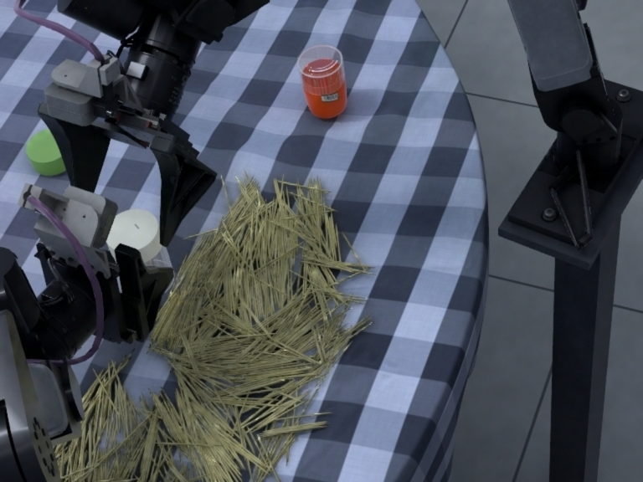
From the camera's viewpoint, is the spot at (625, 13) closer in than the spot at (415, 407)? no
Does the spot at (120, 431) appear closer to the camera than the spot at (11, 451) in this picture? no
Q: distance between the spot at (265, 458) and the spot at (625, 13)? 64.3 in or so.
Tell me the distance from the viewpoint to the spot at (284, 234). The spot at (284, 234) sits about 50.5 in away.
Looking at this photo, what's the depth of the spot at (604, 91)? 45.2 in, roughly.
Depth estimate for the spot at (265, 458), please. 44.4 in.
